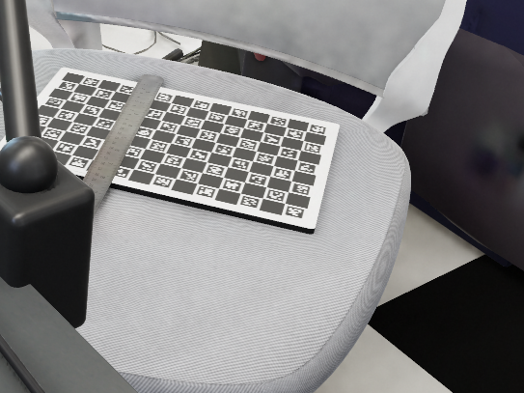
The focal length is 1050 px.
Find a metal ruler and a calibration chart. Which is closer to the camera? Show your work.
Metal ruler: at (147, 84), depth ≈ 110.9 cm
Calibration chart: at (294, 156), depth ≈ 100.3 cm
Compare the depths: 100.3 < 110.9
Closer: calibration chart
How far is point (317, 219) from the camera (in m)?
0.923
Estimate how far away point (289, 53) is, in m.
1.116
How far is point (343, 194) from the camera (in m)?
0.955
